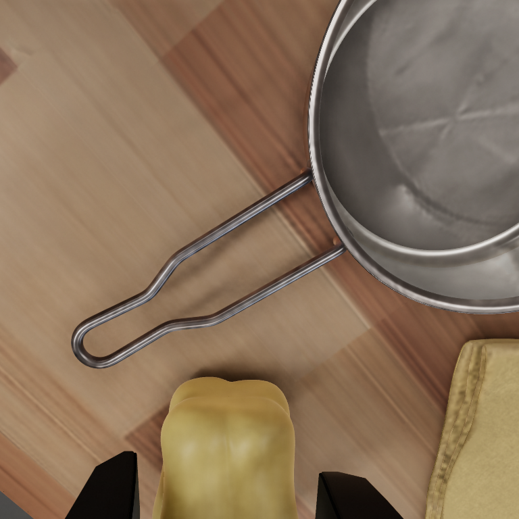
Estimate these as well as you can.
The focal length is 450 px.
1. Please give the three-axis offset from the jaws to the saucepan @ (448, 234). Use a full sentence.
To bring the fingertips to the saucepan, the gripper must move 6.8cm right, 7.1cm up and 2.7cm forward.
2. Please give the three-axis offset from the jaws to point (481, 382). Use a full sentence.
To bring the fingertips to point (481, 382), the gripper must move 8.4cm right, 2.2cm up and 2.2cm forward.
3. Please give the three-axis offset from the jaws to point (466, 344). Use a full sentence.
To bring the fingertips to point (466, 344), the gripper must move 8.0cm right, 3.3cm up and 2.6cm forward.
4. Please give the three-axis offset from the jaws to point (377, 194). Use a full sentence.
To bring the fingertips to point (377, 194), the gripper must move 4.5cm right, 8.3cm up and 2.7cm forward.
